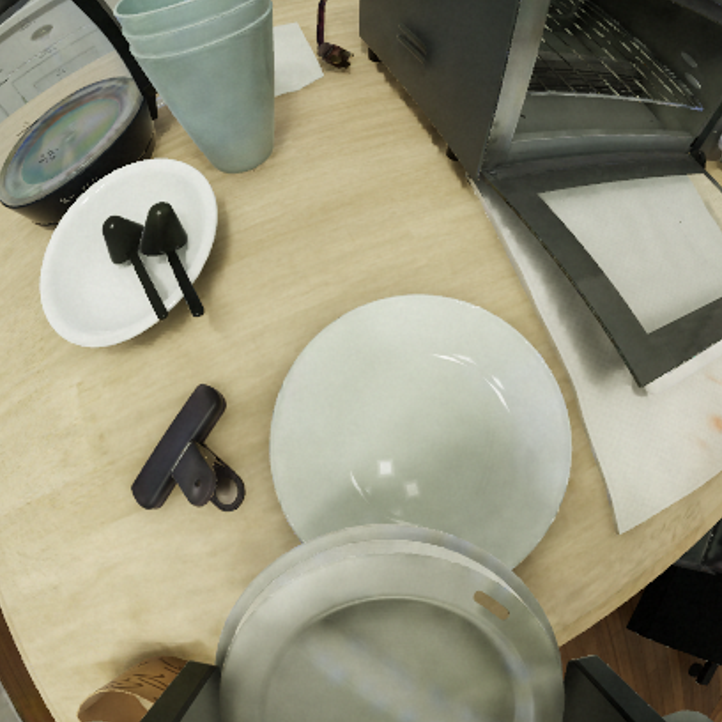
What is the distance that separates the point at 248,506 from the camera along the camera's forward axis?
21.7 centimetres

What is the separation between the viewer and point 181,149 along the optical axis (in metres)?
0.30

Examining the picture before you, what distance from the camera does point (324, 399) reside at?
22.5 centimetres

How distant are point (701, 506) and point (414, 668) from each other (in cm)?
29.5

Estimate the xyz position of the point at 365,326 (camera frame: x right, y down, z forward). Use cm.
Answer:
(0.3, -2.0, 23.1)

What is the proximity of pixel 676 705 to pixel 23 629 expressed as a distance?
6.735 ft

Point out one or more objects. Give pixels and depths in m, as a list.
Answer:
- stacked blue-green plastic cups (227,87): 0.192 m
- black clip (206,473): 0.192 m
- black scoop (154,241): 0.230 m

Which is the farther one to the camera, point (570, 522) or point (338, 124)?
point (338, 124)

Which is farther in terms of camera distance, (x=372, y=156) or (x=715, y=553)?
(x=715, y=553)

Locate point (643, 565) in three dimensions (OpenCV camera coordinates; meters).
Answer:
(0.199, 0.137, 0.204)

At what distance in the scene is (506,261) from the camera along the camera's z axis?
0.26 metres

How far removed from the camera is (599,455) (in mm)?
221

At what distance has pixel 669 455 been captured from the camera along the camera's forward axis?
0.22m

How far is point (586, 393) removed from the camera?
0.762ft

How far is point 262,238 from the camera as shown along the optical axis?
26.7cm

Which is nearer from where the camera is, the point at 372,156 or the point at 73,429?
the point at 73,429

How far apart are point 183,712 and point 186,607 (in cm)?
19.4

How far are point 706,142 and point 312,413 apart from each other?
0.47 meters
